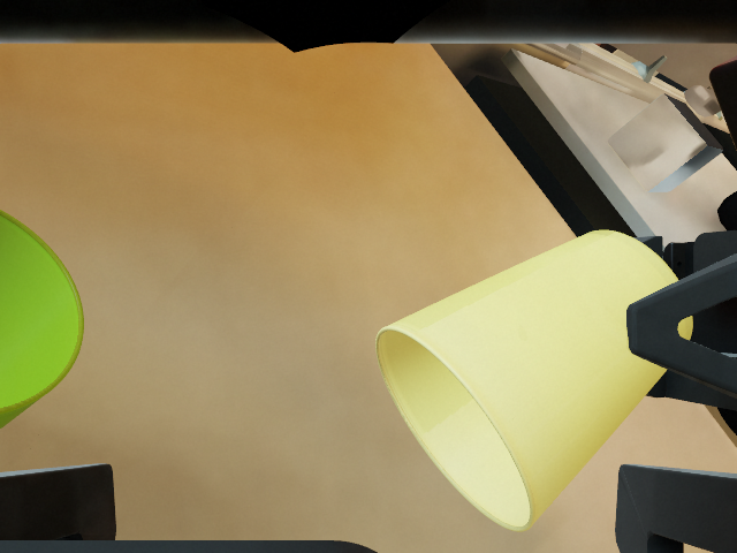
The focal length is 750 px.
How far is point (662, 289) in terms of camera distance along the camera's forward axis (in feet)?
0.76

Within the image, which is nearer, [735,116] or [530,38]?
[530,38]

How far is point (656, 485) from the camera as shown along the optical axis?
11.3 centimetres

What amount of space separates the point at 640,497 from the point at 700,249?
0.666 feet

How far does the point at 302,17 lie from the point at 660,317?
0.752 ft

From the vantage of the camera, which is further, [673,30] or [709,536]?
[709,536]

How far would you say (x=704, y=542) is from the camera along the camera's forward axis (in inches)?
3.92

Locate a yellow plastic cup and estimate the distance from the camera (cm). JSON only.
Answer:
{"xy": [508, 379], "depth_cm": 20.9}

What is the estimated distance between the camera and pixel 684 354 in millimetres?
228

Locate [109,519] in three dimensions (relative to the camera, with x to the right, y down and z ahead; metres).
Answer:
(-0.045, 0.042, 0.130)

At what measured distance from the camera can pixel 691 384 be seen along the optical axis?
11.87 inches

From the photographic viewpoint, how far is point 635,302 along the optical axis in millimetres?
229

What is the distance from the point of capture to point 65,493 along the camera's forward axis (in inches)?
4.37

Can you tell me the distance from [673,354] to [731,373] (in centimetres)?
2.1

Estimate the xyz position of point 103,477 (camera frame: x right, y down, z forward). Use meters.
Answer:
(-0.045, 0.034, 0.126)

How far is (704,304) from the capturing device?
0.23 meters

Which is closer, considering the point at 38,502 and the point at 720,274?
the point at 38,502
